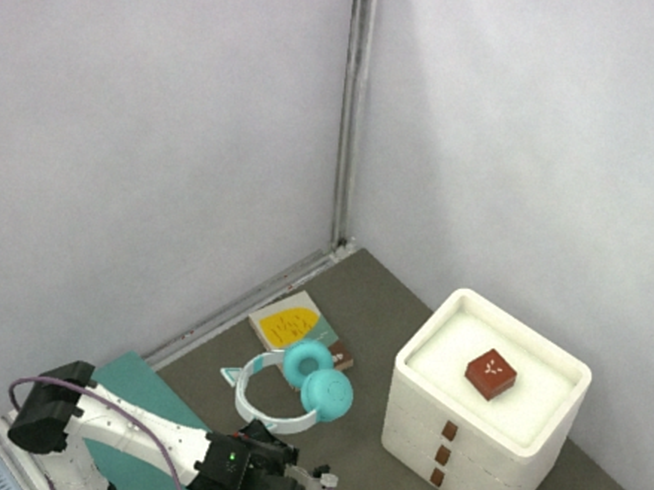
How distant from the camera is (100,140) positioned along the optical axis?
4.991 ft

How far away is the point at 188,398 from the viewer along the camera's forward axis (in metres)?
1.828

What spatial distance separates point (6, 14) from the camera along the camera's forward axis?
1.276 meters

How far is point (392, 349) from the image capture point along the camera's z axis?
6.311 feet

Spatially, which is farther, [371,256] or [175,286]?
[371,256]

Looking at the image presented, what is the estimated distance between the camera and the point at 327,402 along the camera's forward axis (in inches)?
62.56

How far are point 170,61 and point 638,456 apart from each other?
1.025m

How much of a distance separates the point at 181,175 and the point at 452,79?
48.9 centimetres

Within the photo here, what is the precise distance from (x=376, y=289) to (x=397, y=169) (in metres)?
0.284

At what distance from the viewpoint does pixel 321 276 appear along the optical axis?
80.22 inches

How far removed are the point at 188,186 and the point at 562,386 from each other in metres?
0.723

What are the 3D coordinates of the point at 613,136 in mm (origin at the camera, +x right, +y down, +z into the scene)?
(408, -155, 1378)

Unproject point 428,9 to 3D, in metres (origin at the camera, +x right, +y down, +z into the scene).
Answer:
(0.164, -0.382, 1.577)

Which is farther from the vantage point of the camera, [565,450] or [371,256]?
[371,256]

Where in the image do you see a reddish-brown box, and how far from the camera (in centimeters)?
(498, 373), 156.3 centimeters

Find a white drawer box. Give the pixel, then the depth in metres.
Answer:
[516,425], 1.544 metres

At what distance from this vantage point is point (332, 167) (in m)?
1.972

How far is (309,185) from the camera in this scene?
6.425 ft

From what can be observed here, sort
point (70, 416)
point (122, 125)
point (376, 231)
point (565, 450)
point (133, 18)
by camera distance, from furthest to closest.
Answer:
point (376, 231), point (565, 450), point (122, 125), point (133, 18), point (70, 416)
